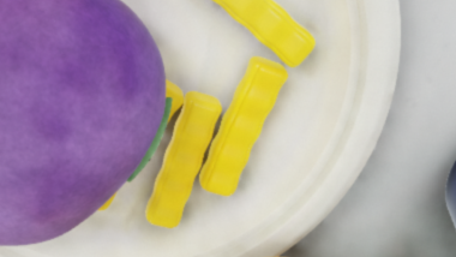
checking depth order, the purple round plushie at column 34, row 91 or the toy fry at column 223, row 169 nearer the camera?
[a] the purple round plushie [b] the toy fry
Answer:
[a]
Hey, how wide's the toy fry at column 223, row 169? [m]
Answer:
0.014 m.
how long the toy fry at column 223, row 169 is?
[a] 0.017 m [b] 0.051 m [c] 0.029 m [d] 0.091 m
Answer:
[b]
